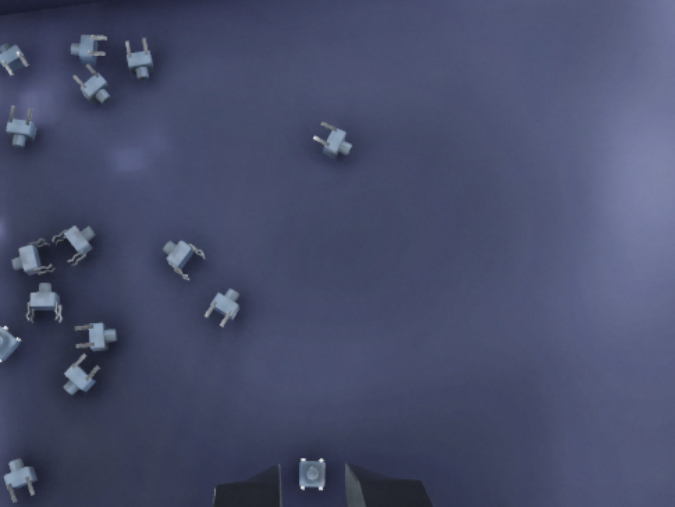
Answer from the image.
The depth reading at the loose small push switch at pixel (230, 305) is 0.26 m.
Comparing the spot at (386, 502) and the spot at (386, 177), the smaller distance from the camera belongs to the spot at (386, 502).
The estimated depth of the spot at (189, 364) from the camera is 0.26 m.
